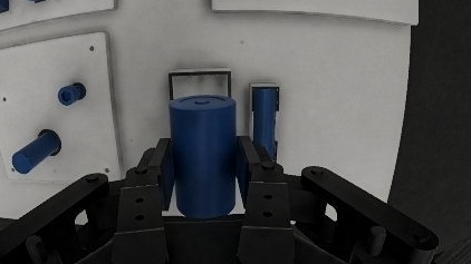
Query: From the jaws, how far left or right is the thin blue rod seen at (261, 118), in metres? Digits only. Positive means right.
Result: 0.037
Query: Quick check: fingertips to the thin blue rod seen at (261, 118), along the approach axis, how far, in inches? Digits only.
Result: 1.9
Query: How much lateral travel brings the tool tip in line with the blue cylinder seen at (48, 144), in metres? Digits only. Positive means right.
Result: -0.114
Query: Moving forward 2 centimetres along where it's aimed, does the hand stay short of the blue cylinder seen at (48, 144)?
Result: yes
